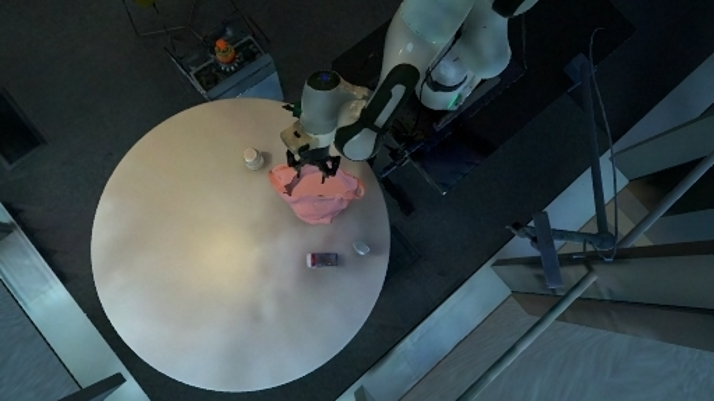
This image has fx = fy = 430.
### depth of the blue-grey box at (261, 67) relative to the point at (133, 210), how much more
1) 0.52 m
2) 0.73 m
2)

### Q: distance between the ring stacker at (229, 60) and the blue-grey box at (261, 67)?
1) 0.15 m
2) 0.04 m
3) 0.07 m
1)

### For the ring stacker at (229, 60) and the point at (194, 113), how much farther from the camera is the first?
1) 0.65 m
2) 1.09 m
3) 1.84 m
1)

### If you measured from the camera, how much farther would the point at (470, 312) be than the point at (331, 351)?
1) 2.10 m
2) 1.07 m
2)

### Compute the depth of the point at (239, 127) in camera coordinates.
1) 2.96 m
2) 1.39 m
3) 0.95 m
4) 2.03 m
2)

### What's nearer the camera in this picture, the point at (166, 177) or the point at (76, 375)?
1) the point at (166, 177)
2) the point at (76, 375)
1)

